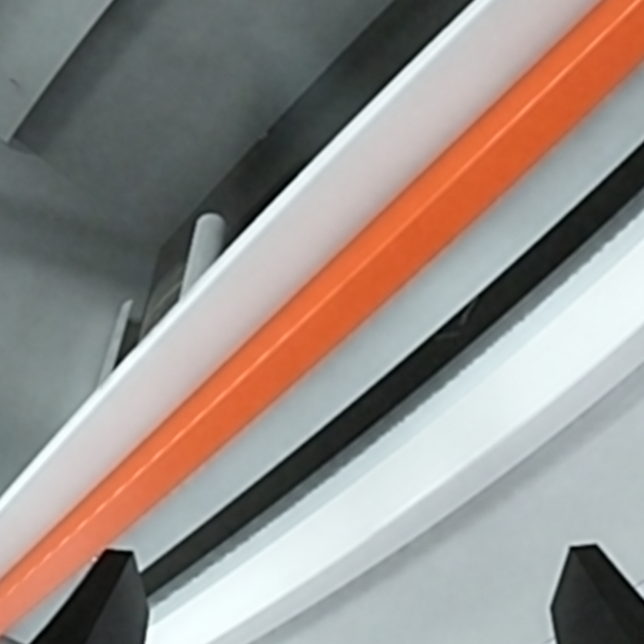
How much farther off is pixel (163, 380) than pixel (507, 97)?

approx. 7 centimetres

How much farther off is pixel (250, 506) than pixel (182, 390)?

approx. 10 centimetres

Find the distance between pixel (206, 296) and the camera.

approx. 31 centimetres

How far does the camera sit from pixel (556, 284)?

approx. 32 centimetres

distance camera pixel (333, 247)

approx. 30 centimetres

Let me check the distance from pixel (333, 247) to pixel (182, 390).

approx. 11 centimetres

